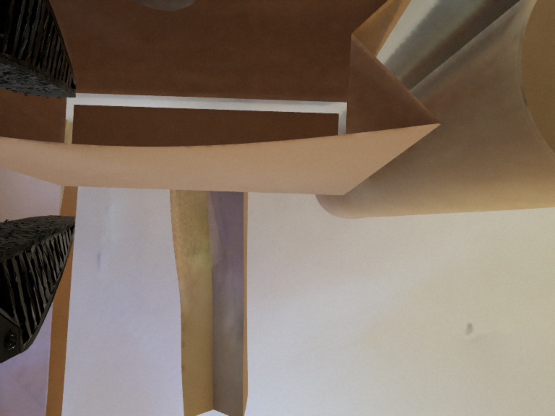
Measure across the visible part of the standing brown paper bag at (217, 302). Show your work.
True span ~ 6.2 cm
Edge pixels: (179, 302), (246, 302)
Apparent span = 246 - 179 = 67 px
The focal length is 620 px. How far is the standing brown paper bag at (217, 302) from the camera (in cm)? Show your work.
Depth = focal length * true span / apparent span = 620 * 6.2 / 67 = 57.4 cm
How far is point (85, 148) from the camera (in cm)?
20.7
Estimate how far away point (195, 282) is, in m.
0.573
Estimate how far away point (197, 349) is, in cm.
57.5
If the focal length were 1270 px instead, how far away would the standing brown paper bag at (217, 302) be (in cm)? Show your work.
Depth = focal length * true span / apparent span = 1270 * 6.2 / 67 = 117.5 cm
